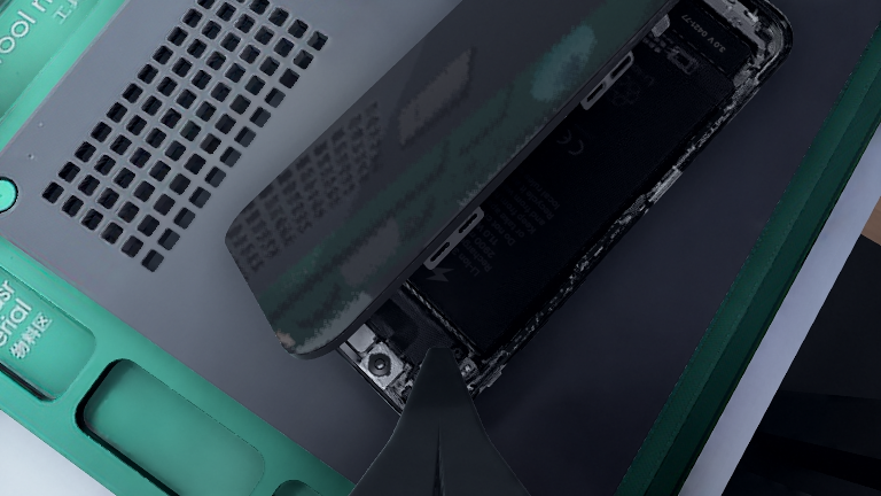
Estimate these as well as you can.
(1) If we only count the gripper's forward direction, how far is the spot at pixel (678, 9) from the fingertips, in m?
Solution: 0.08 m
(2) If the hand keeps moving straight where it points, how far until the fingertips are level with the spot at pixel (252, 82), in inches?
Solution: 3 in
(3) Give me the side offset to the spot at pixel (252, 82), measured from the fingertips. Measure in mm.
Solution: left: 53 mm
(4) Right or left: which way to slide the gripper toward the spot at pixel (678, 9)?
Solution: right
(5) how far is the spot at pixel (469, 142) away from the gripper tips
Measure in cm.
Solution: 5 cm
